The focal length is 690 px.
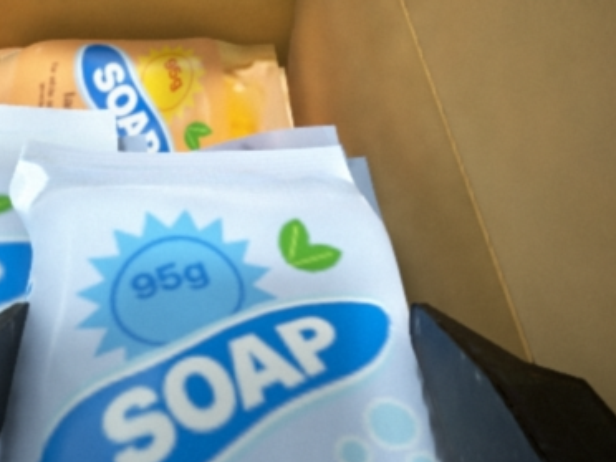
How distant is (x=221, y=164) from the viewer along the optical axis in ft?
0.535

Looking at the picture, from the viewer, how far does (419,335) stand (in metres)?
0.119

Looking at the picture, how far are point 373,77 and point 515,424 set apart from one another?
13.0 centimetres

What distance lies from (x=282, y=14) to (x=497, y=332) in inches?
7.83

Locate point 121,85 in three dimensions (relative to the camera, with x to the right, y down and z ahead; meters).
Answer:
(-0.077, -0.060, 0.273)

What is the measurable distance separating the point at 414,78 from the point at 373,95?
3.4 cm

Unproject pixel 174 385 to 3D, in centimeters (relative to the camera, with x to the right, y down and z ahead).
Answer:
(-2.1, 2.4, 10.7)

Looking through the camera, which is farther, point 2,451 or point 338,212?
point 338,212

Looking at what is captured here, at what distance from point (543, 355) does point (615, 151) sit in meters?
0.037

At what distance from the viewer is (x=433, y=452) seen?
114 millimetres

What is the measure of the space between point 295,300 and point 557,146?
5.1 centimetres

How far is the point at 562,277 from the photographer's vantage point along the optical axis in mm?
120

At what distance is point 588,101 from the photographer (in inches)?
4.44

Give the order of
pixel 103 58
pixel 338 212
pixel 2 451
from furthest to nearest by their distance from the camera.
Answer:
pixel 103 58
pixel 338 212
pixel 2 451

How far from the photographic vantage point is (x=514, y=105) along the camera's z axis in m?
0.129

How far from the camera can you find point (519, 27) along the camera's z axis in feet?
0.417

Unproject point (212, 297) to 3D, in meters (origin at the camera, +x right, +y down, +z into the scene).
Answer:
(-0.016, 0.011, 0.118)

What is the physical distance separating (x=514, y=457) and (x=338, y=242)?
6.0 centimetres

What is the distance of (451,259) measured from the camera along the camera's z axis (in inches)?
6.16

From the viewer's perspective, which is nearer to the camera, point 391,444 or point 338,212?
point 391,444

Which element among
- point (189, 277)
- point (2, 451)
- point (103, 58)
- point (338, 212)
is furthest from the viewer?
point (103, 58)

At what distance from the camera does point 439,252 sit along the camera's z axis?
163 mm

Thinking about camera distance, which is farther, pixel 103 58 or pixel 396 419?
pixel 103 58
